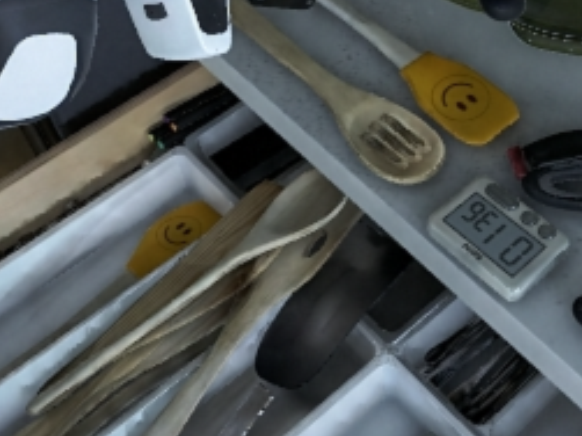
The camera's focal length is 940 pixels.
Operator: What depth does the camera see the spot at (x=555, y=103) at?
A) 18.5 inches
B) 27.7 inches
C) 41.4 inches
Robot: B
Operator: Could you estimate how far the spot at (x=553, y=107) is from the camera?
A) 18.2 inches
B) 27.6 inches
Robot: B
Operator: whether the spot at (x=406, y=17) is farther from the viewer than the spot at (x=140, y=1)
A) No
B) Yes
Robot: B
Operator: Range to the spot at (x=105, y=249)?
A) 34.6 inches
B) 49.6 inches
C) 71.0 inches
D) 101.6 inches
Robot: A
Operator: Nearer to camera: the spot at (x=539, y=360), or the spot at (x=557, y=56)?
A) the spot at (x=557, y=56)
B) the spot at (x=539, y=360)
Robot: B
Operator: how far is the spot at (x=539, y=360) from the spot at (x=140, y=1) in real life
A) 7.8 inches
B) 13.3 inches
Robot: B
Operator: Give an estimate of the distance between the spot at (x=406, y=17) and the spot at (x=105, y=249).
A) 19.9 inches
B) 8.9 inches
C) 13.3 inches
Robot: C
